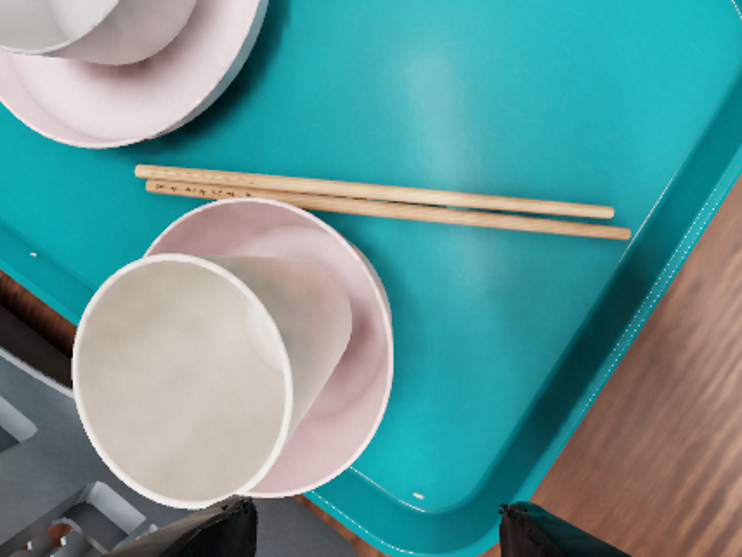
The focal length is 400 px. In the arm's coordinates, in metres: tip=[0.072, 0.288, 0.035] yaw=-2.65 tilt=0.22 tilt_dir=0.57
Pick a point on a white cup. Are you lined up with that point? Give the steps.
White cup: at (201, 410)
Spot straight below the gripper: (450, 326)
Offset right in the picture ≈ -0.092 m
Offset up in the picture ≈ -0.024 m
Picture right, in the arm's axes = (cos(yaw), sin(yaw)) = (cos(-2.65), sin(-2.65)) = (-0.882, -0.472)
Picture up, in the arm's axes = (-sin(yaw), cos(yaw)) = (0.472, -0.882)
Move = offset right * picture right + offset up * picture up = -0.092 * (-0.882, -0.472) + (-0.024) * (0.472, -0.882) = (0.070, 0.065) m
New position = tip + move = (0.072, 0.288) + (0.070, 0.065) = (0.142, 0.353) m
Length of the move = sqrt(0.070^2 + 0.065^2) = 0.096 m
Lined up (within 0.02 m)? 0.096 >= 0.02, so no
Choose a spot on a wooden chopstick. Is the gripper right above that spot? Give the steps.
Wooden chopstick: at (143, 170)
Spot straight below the gripper: (450, 326)
Offset right in the picture ≈ -0.164 m
Offset up in the picture ≈ 0.077 m
Picture right, in the arm's axes = (cos(yaw), sin(yaw)) = (cos(-2.65), sin(-2.65)) = (-0.882, -0.472)
Picture up, in the arm's axes = (-sin(yaw), cos(yaw)) = (0.472, -0.882)
Move = offset right * picture right + offset up * picture up = -0.164 * (-0.882, -0.472) + 0.077 * (0.472, -0.882) = (0.181, 0.009) m
New position = tip + move = (0.072, 0.288) + (0.181, 0.009) = (0.253, 0.297) m
Length of the move = sqrt(0.181^2 + 0.009^2) = 0.181 m
Lined up (within 0.02 m)? 0.181 >= 0.02, so no
